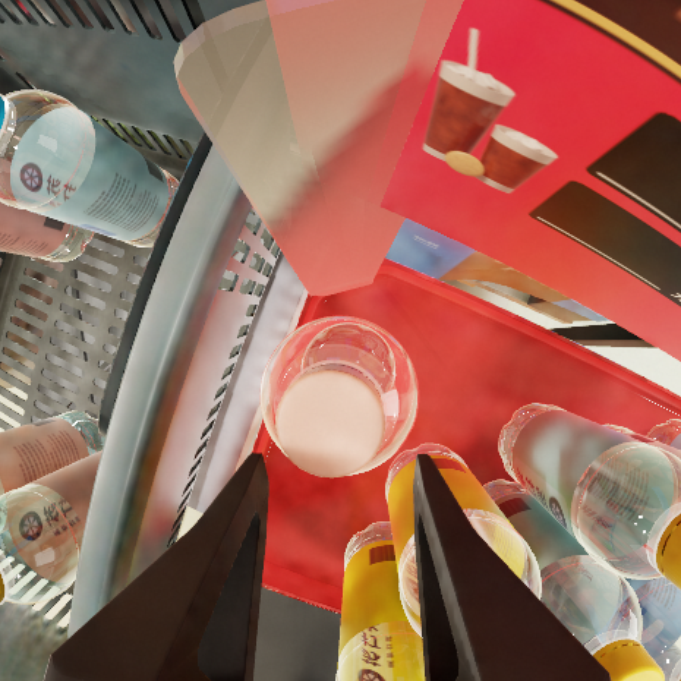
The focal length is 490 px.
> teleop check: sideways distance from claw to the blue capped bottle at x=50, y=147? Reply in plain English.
Looks like 5.2 inches to the left.
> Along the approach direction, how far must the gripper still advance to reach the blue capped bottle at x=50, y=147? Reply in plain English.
I'd say 4.5 inches.
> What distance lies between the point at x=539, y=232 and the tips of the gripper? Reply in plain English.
Close to 3.0 inches.
